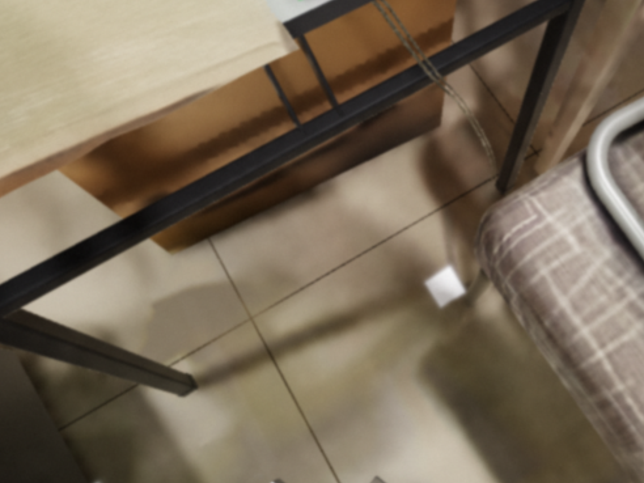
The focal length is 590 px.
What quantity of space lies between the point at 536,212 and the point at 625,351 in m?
0.160

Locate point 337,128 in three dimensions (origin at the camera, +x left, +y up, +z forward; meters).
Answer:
(-0.017, 0.108, 0.566)

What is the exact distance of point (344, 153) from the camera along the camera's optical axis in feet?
3.392

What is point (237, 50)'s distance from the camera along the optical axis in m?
0.315

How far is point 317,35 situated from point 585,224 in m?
0.384

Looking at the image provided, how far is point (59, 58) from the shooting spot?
32.4 centimetres

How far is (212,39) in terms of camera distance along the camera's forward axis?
1.044 feet

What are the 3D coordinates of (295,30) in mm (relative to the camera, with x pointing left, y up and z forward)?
(13, 117, 329)

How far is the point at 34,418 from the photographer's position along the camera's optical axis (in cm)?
96.0

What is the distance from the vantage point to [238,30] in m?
0.318

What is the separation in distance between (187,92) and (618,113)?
1.524 feet

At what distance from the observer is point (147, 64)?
0.318 meters

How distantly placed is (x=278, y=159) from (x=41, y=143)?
26.7 centimetres

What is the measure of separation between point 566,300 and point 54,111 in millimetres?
447

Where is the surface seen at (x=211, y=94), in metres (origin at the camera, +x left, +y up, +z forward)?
(0.124, 0.174, 0.728)

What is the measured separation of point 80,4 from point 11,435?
70.6 cm

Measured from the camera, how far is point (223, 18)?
1.055 ft

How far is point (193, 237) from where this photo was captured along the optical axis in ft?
3.511
